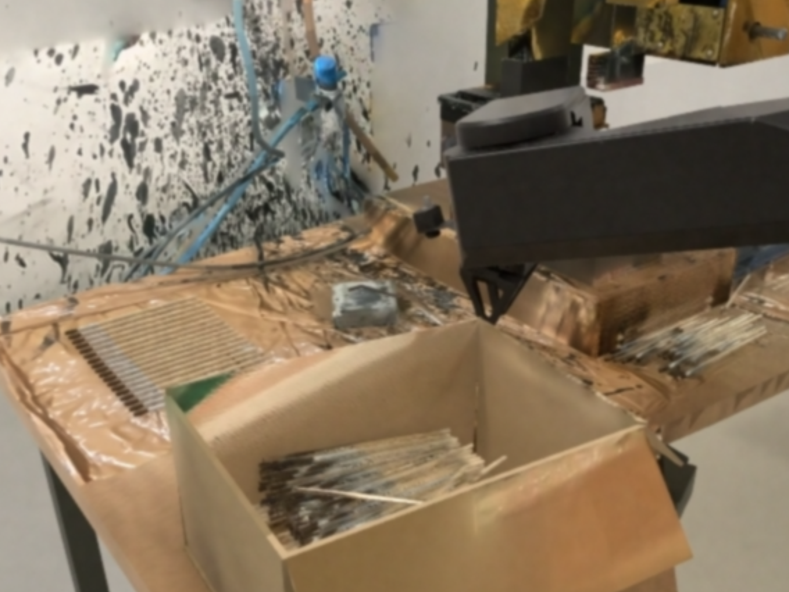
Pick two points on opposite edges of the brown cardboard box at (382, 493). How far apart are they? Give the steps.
Physical size ≈ 34.2 cm
Edges: (200, 576), (602, 394)
Apparent size = √((602 - 200)² + (576 - 394)²) = 441 px
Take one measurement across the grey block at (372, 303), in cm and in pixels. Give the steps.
Physical size ≈ 8.2 cm
Edges: (332, 306), (397, 302)
Apparent size = √((397 - 332)² + (306 - 302)²) = 65 px
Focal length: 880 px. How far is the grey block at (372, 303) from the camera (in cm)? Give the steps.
Distance = focal length × physical size / apparent size = 880 × 8.2 / 65 = 111.0 cm
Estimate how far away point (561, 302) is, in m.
1.038
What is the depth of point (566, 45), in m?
1.063
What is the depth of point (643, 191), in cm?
56.0
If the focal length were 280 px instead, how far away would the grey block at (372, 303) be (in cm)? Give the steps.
Distance = focal length × physical size / apparent size = 280 × 8.2 / 65 = 35.3 cm
